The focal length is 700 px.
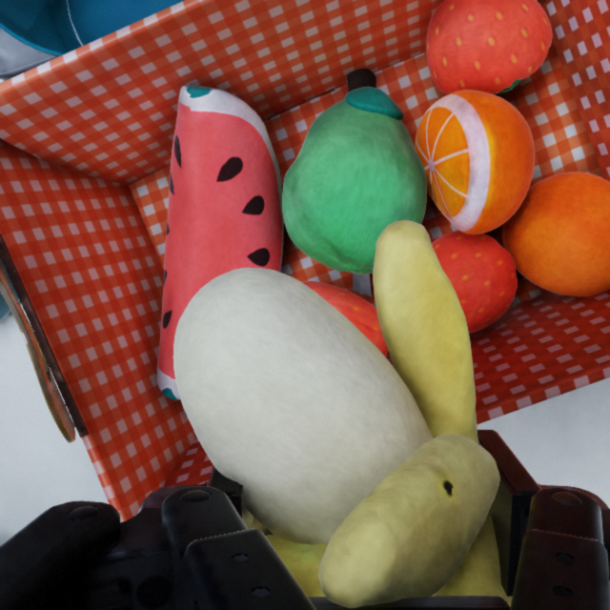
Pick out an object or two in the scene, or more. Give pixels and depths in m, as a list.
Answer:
- green toy (329, 184): 0.279 m
- stuffed banana (319, 483): 0.131 m
- stuffed orange (478, 127): 0.269 m

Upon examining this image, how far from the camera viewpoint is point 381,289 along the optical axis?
0.511 ft

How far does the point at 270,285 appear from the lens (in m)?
0.137

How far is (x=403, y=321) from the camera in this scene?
0.498ft

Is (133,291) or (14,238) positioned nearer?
(14,238)

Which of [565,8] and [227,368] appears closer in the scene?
[227,368]

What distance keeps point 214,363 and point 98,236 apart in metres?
0.203

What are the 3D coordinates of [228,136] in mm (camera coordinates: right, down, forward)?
(-31, -69, 286)

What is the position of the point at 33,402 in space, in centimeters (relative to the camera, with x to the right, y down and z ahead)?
(-14.5, 5.2, 37.5)

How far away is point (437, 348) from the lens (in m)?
0.151

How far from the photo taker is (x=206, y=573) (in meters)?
0.094

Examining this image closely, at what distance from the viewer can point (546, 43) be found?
288 millimetres

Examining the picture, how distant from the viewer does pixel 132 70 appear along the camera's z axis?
267 mm

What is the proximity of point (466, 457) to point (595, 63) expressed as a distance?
0.791 ft

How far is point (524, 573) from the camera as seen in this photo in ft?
0.306

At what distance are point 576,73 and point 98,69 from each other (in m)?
0.204

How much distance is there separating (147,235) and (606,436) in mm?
248

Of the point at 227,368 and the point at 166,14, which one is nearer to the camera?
the point at 227,368
